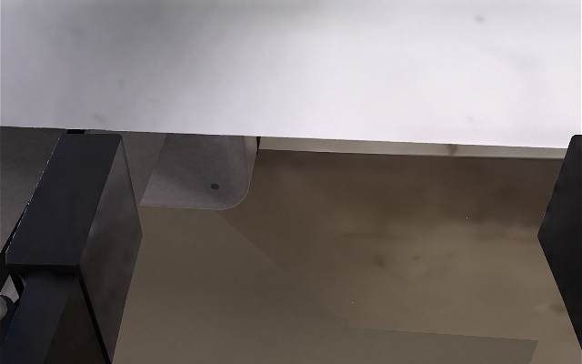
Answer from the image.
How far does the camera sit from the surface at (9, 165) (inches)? 22.7
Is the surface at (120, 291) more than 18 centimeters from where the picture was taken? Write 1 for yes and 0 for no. 0
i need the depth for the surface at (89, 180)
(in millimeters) 75
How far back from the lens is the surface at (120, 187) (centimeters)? 8.1
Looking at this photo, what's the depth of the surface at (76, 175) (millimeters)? 76
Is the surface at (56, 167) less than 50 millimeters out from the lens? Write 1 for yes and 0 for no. 0
